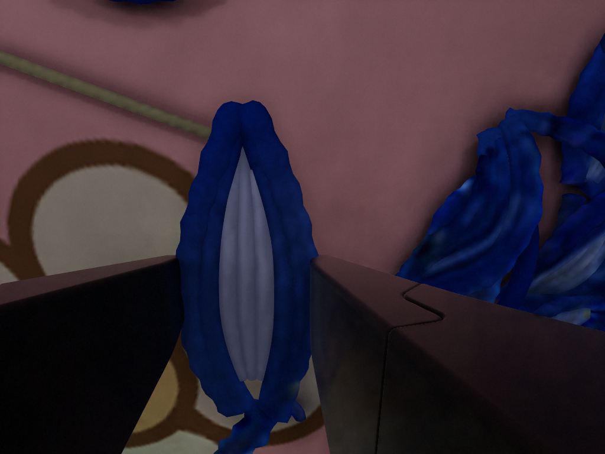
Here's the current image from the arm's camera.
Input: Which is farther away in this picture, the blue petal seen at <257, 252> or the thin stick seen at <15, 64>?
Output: the thin stick
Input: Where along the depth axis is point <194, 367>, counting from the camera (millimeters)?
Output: approximately 85 millimeters
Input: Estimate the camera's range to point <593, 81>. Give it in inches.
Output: approximately 4.2 inches
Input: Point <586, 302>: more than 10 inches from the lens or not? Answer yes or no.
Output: no
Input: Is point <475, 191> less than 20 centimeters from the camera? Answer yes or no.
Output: yes
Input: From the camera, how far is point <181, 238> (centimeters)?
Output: approximately 7.5 centimeters
